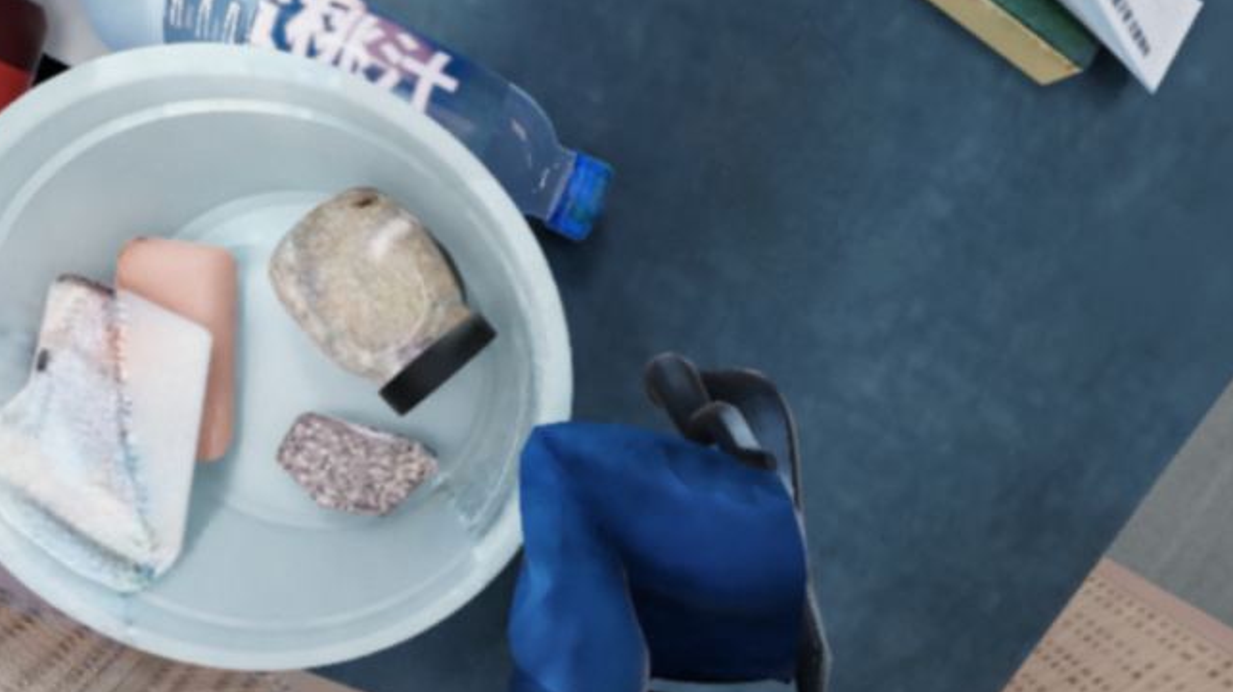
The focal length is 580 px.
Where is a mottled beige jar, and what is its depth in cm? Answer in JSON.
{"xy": [390, 311], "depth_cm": 26.5}
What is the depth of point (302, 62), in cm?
21.6
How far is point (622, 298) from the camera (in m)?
0.343
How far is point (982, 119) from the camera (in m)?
0.346
